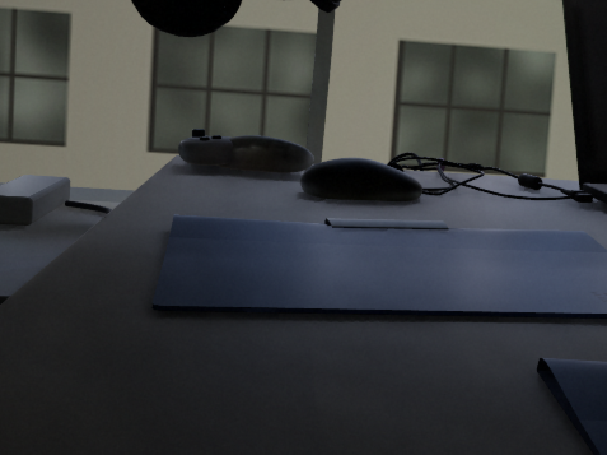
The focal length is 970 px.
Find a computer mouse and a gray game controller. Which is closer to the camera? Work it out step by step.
Computer mouse: at (382, 179), depth ≈ 89.2 cm
Gray game controller: at (200, 145), depth ≈ 99.0 cm
Compare the depths: 89.2 < 99.0
Closer: computer mouse
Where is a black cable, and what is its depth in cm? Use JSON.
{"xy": [530, 182], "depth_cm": 105.0}
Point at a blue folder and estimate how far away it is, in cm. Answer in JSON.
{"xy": [412, 283], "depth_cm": 57.3}
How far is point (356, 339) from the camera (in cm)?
46.9
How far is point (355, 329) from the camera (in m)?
0.486
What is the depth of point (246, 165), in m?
1.004
